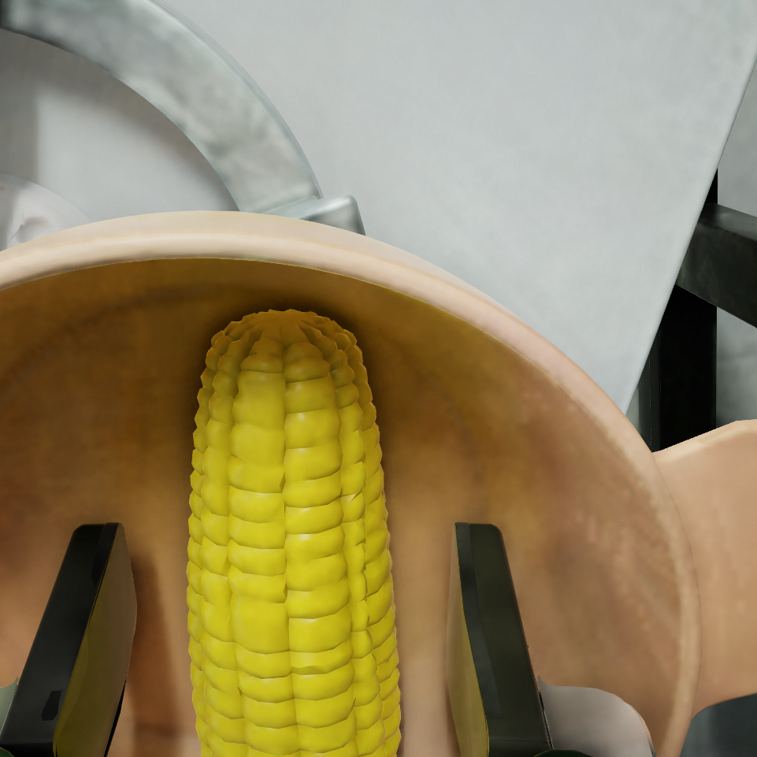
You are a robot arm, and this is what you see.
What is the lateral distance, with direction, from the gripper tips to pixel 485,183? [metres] right by 0.034 m
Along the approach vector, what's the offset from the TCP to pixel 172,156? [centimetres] 5.5 cm
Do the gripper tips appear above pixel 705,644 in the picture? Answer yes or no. yes
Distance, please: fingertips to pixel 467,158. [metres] 0.078 m
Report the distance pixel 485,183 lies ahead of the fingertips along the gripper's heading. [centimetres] 5.8 cm
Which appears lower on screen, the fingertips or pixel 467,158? the fingertips
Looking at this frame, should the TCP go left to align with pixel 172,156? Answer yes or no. yes
